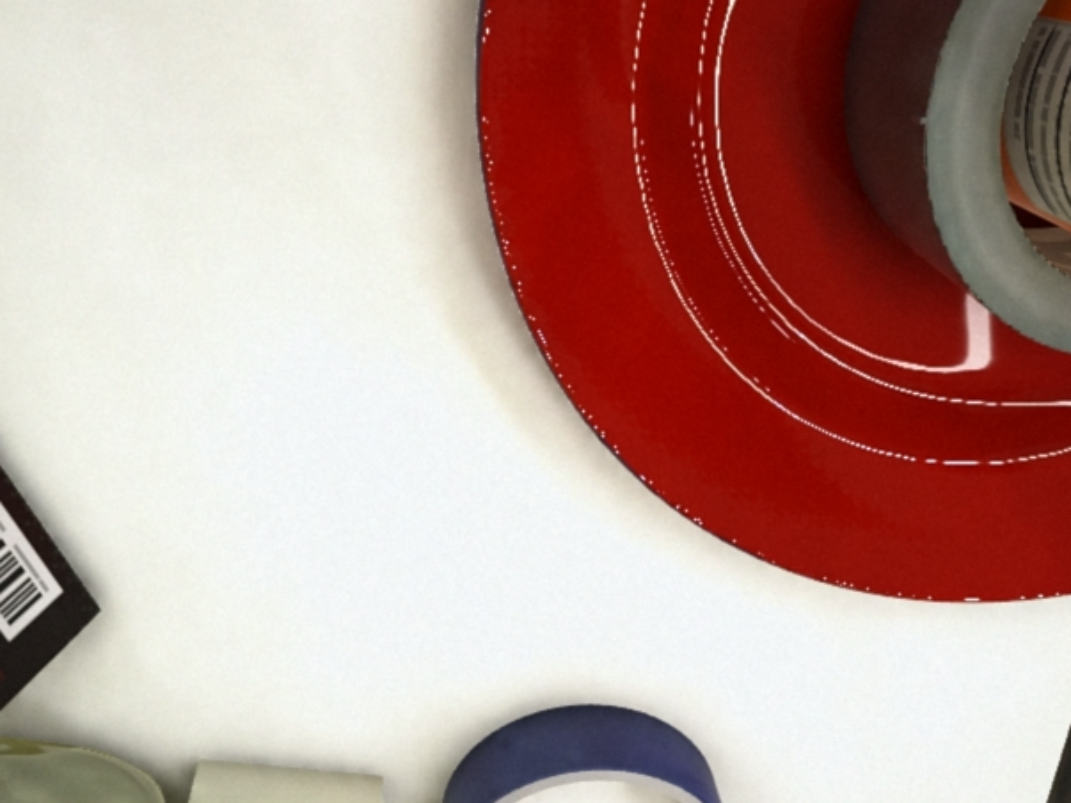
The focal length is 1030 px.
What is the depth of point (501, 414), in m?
0.264
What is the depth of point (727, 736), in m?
0.312
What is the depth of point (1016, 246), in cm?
19.7
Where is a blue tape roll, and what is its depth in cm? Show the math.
Location: (690, 779)
Endpoints: (460, 763), (708, 763)
Size in pixels = 708 - 460 = 248 px
Actual size ≈ 7.4 cm
Depth = focal length × actual size / size in pixels = 1030 × 7.4 / 248 = 30.7 cm
